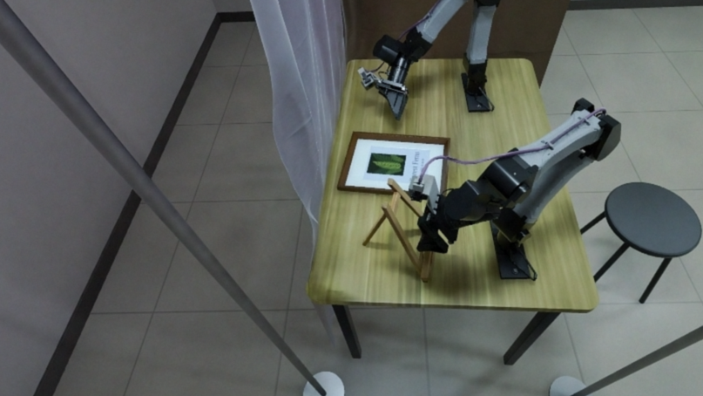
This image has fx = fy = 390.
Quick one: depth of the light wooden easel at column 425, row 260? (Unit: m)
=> Approximately 0.97 meters.
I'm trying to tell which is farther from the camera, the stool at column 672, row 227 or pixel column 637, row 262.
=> Pixel column 637, row 262.
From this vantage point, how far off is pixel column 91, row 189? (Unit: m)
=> Approximately 1.91 meters.
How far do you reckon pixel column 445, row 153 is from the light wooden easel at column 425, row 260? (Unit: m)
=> Approximately 0.39 meters.
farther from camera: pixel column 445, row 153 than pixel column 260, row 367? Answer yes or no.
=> No.
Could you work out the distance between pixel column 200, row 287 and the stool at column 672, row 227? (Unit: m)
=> Approximately 1.94 meters.
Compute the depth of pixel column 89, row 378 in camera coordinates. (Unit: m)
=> Approximately 1.70 meters.
